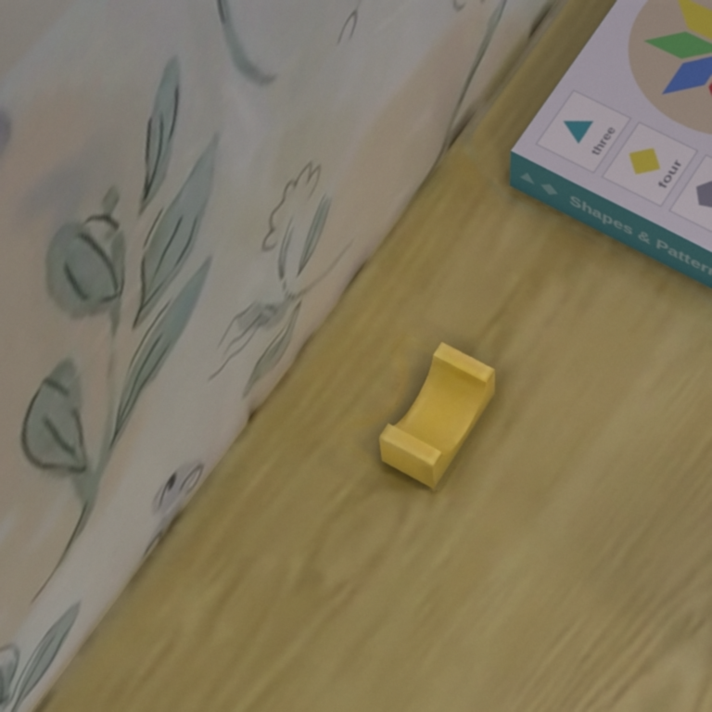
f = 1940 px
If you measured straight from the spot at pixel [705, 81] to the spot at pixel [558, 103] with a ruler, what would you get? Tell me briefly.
roughly 7.7 cm
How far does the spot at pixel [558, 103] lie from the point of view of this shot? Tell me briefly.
100.7 cm.
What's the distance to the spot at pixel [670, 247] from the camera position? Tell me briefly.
98.2 cm.
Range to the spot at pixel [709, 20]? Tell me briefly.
102.5 cm from the camera.
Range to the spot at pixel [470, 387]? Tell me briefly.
95.4 cm from the camera.
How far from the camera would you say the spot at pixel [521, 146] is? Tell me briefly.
The camera is 99.7 cm from the spot at pixel [521, 146].
